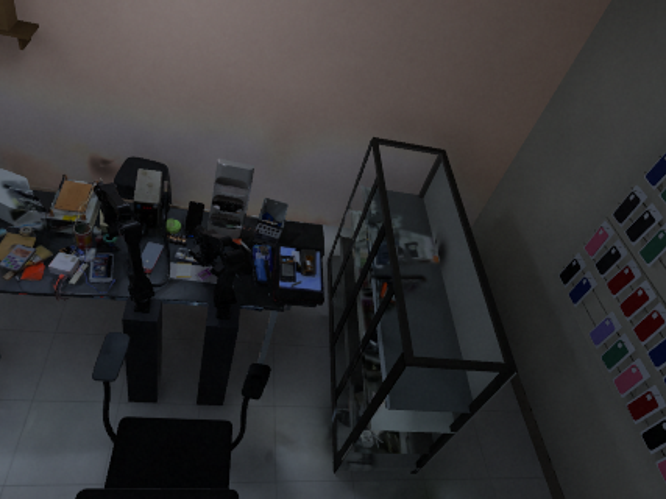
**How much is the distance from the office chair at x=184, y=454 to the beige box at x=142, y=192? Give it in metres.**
1.19 m.

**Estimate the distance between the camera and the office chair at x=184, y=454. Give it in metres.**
2.02 m.

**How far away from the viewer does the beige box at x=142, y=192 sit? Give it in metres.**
2.34 m.

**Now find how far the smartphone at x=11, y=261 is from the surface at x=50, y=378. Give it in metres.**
0.78 m.

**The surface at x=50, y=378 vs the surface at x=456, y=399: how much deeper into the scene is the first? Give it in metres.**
0.35 m.

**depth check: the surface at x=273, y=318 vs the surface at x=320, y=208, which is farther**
The surface at x=320, y=208.

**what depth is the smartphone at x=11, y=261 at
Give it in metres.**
2.07 m.

